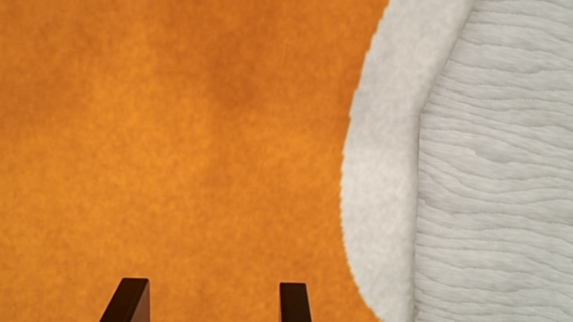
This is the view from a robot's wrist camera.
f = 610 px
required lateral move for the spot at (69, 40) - Left.
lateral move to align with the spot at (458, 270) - Right by 0.09 m.
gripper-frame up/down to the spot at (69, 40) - Up by 0.07 m.
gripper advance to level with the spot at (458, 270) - 0.07 m.
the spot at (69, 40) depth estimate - 0.20 m.
